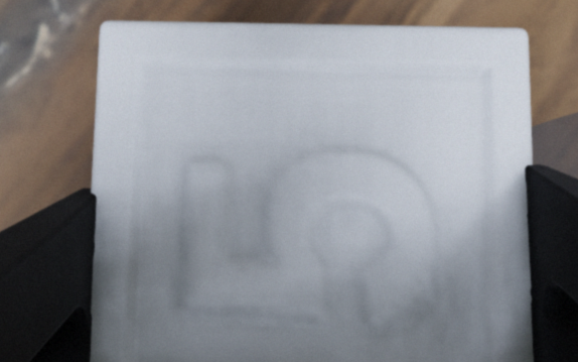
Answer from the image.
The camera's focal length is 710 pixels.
how far away is pixel <215, 39> from pixel <48, 184>
Report lengths in inches. Return JSON. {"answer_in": 4.2}
Assess if pixel <48, 184> is at a larger distance from the camera than pixel <420, 124>. Return JSON. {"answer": true}
Is the camera closer to pixel <24, 92> than to pixel <102, 215>? Return JSON. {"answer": false}
Is pixel <170, 158> more than 6 inches from where the picture was taken? Return JSON. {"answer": false}
Is pixel <215, 39> in excess of 4 inches from the lens? Return JSON. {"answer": false}
Estimate the distance between the camera and pixel <221, 190>. Report lengths in inches. Return JSON. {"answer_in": 3.2}
